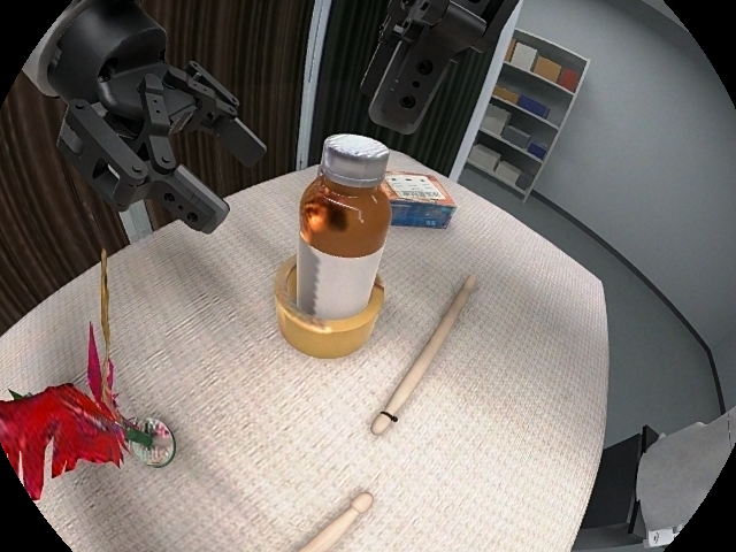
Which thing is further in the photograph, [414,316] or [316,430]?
[414,316]

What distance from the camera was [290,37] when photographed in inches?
18.16

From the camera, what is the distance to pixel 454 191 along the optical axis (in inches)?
21.45

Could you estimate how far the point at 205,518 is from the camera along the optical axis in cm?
12.2

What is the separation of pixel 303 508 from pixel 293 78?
31.45 inches

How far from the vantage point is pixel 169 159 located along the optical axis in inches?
3.93

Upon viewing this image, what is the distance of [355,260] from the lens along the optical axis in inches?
6.98

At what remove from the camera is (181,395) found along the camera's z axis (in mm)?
181

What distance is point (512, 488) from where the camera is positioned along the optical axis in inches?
6.86

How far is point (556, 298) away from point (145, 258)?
0.584 metres

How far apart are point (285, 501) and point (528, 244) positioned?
53.2 centimetres

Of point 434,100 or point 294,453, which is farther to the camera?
point 434,100

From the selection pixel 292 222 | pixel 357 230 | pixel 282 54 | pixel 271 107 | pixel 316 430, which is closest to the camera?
pixel 357 230

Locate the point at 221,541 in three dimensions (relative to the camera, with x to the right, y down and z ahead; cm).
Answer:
(-10.4, 18.9, 11.3)

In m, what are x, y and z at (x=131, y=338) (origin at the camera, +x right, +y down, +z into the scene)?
(-0.230, 0.061, 0.198)

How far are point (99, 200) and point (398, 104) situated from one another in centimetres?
47.9

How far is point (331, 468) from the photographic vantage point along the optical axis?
174 millimetres
